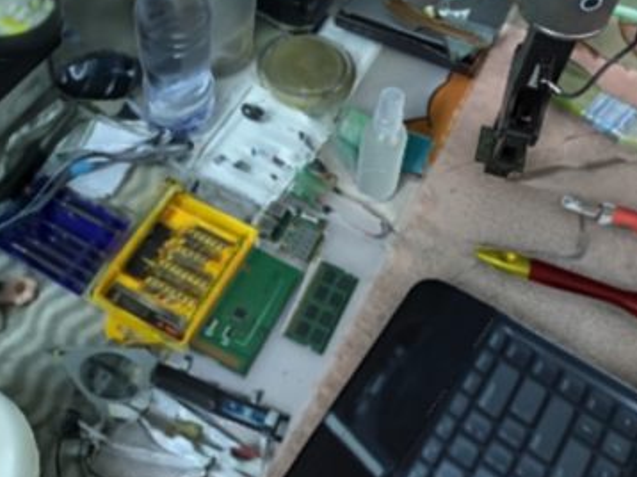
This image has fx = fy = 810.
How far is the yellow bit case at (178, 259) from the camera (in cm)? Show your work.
Physical size ≈ 12.3 cm
Opposite edges: (124, 343), (214, 206)
Size in the image = √((214 − 124)² + (343 − 206)²) = 164 px
Depth = focal length × physical size / size in the image = 810 × 12.3 / 164 = 60.8 cm
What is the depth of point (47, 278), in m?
0.596
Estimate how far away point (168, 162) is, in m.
0.655
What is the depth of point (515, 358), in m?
0.534
